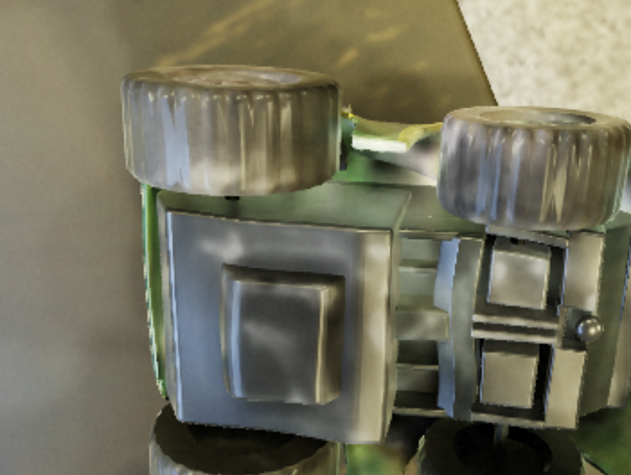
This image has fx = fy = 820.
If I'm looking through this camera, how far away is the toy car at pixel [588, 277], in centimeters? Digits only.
10.6

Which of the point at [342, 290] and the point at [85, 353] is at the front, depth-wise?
point at [342, 290]

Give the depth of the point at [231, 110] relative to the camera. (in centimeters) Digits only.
9.4

